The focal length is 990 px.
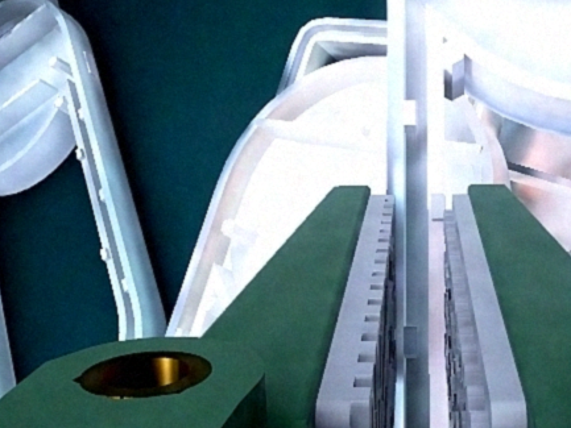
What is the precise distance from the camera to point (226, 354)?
4.8 centimetres

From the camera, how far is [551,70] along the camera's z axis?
13.6 cm

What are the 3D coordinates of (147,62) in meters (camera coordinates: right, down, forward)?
(-0.042, -0.046, 0.308)

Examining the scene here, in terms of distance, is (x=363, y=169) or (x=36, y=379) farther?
(x=363, y=169)

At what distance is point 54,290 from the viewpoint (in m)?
0.30

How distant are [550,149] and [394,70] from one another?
0.08m

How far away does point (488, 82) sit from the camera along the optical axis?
0.13 m

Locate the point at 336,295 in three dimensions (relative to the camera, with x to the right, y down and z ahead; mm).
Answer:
(4, 6, 75)

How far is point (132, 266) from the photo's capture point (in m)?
0.26

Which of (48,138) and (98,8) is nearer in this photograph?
(48,138)

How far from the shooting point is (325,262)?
84 millimetres

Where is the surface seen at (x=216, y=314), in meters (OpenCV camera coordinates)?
(-0.014, 0.020, 0.202)

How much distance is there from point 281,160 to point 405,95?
0.264 feet

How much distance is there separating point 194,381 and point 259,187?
6.68 inches

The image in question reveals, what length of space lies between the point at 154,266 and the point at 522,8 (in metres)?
0.16

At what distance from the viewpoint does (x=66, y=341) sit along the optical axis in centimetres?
28.7

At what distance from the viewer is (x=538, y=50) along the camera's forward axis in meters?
0.14

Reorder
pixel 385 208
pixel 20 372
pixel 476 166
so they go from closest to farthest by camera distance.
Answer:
1. pixel 385 208
2. pixel 476 166
3. pixel 20 372

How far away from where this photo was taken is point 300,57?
0.695ft

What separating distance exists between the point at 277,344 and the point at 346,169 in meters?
0.14

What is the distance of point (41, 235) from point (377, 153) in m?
0.14

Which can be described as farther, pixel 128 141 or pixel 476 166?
pixel 128 141

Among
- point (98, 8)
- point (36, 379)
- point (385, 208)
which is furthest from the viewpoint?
point (98, 8)
